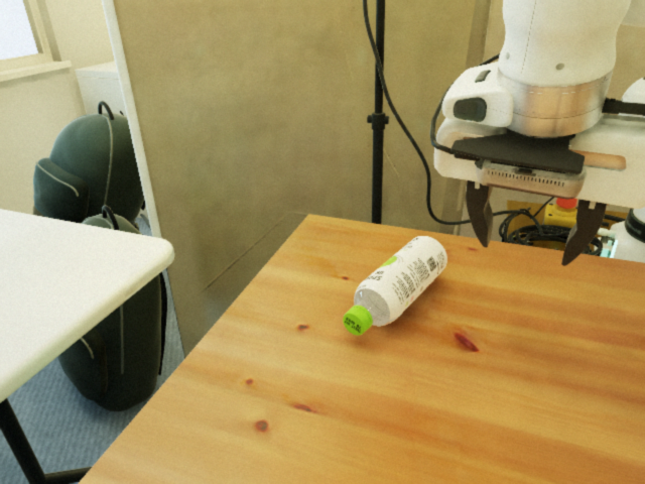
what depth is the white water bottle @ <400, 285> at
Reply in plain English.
It's 56.3 cm away.
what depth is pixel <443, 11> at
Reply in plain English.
It's 116.3 cm away.
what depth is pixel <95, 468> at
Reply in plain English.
It's 41.7 cm away.
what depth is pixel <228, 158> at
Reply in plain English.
It's 111.2 cm away.
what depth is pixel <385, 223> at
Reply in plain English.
It's 139.6 cm away.
